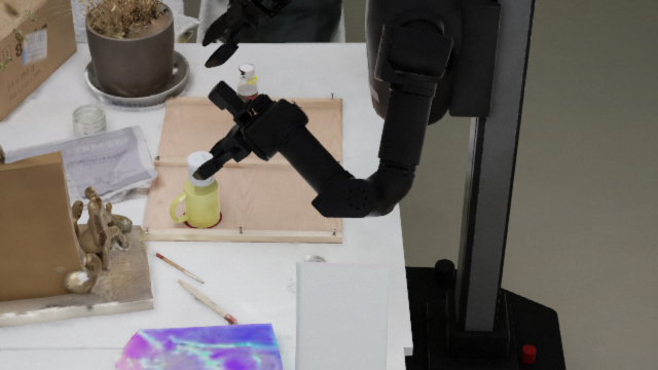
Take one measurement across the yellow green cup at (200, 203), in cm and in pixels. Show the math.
Physical size ≈ 10.7 cm
Opposite edges: (171, 202), (218, 204)
Size in pixels = √((218 - 171)² + (204 - 202)²) = 47 px
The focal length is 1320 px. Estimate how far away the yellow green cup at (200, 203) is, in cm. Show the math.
Distance from the camera = focal length × physical size / size in pixels = 1320 × 10.7 / 47 = 300.5 cm
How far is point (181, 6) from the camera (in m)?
4.234
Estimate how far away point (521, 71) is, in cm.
279.7
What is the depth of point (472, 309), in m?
3.215
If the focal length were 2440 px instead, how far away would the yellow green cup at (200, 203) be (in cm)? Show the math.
Distance from the camera = focal length × physical size / size in pixels = 2440 × 10.7 / 47 = 555.5 cm
